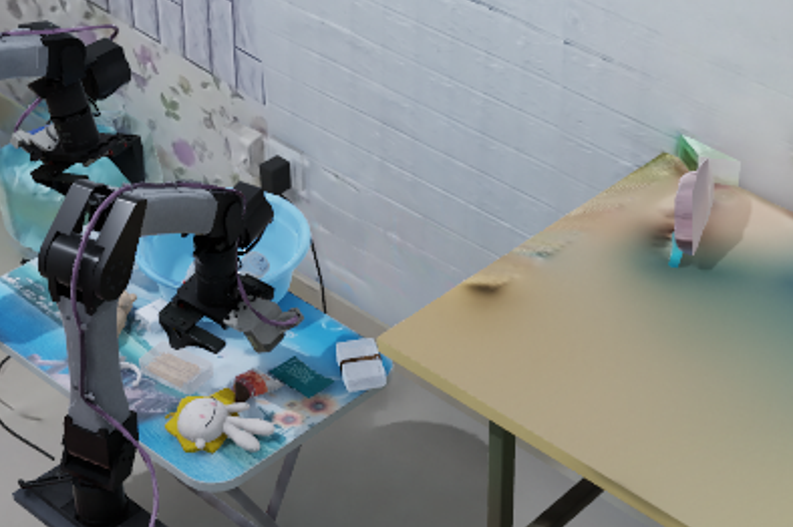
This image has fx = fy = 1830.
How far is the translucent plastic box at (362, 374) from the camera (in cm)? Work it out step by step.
Physical span ~ 5.9 cm
Edge pixels: (342, 378), (384, 371)
Apparent span = sqrt((384 - 342)**2 + (378 - 371)**2) = 43 px
Depth = focal length * physical span / apparent span = 1830 * 5.9 / 43 = 251.1 cm
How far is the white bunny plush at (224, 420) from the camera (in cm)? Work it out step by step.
Physical span ~ 12.9 cm
Edge pixels: (167, 423), (261, 419)
Apparent span = sqrt((261 - 167)**2 + (423 - 419)**2) = 94 px
Depth = focal length * physical span / apparent span = 1830 * 12.9 / 94 = 251.1 cm
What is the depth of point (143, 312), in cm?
266.6
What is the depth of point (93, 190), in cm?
214.5
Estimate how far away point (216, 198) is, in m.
2.306
